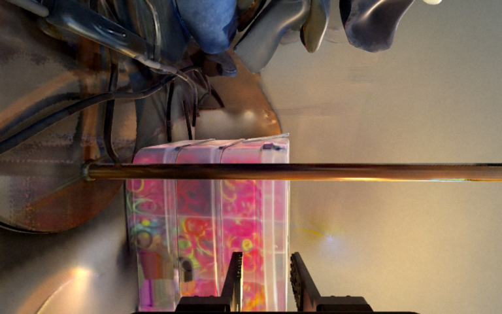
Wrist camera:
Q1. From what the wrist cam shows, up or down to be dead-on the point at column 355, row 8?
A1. Shift up, then it points at the point at column 355, row 8.

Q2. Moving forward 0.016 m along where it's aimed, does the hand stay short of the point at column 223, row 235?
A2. yes

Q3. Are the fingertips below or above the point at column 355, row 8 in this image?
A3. In the image, the fingertips are below the point at column 355, row 8.

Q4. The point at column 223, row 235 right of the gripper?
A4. no

